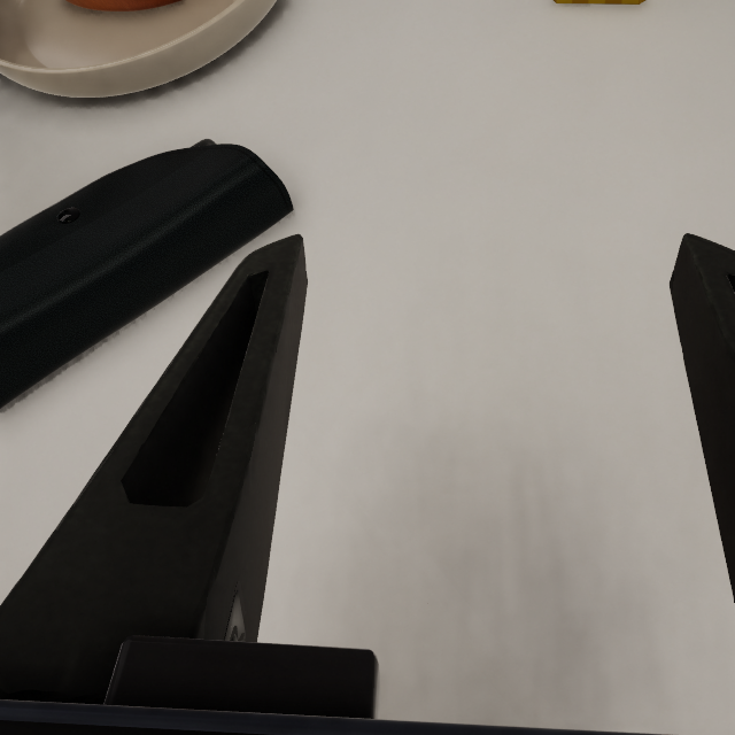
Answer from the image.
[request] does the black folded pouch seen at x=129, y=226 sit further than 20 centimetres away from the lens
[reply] yes
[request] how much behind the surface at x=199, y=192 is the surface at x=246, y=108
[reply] about 7.7 centimetres
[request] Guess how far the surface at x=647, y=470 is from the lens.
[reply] about 31.4 centimetres
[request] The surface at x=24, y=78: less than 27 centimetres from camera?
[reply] no
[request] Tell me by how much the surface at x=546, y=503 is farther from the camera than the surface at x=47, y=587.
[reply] about 24.5 centimetres
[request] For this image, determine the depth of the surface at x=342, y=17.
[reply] about 47.4 centimetres
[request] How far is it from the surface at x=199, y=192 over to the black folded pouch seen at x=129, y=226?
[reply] about 3.4 centimetres
